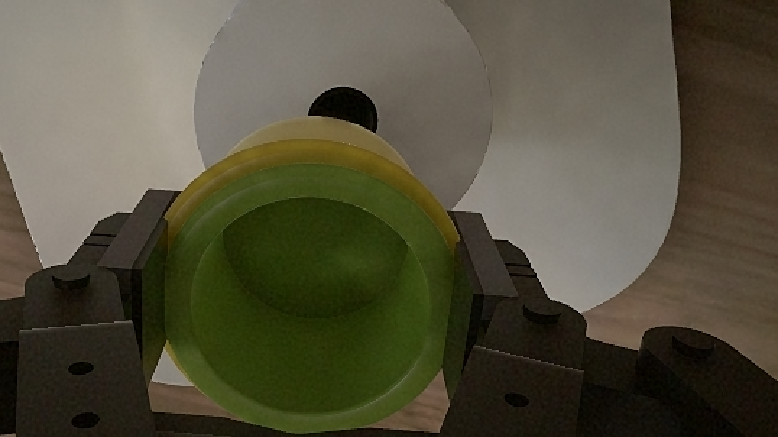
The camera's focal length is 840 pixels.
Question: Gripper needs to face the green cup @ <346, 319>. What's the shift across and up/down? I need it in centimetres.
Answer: 0.7 centimeters right and 2.0 centimeters down.

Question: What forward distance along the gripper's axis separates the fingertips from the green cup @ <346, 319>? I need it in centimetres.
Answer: 1.4 centimeters.

